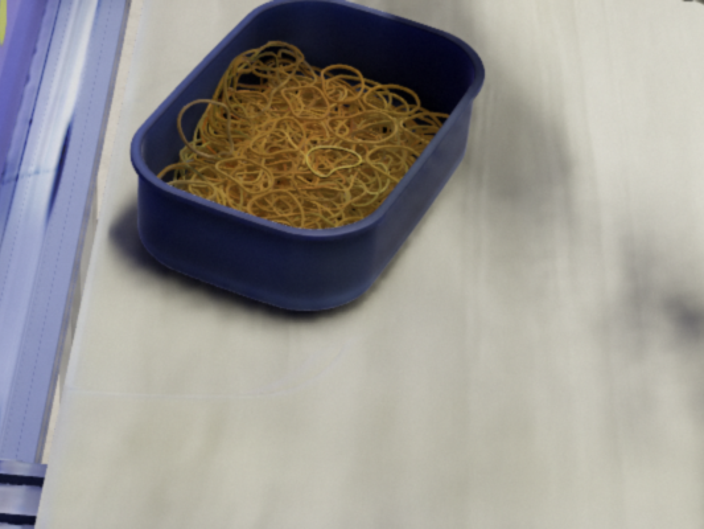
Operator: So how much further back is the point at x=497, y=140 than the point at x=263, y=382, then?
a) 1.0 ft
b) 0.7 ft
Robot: b
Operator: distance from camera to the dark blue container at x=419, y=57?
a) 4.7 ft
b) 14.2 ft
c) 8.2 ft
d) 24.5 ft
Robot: a
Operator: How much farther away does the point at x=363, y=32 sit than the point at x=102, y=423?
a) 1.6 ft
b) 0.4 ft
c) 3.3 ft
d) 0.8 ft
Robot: d
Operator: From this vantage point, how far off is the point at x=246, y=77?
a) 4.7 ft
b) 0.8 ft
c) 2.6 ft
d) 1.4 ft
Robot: a
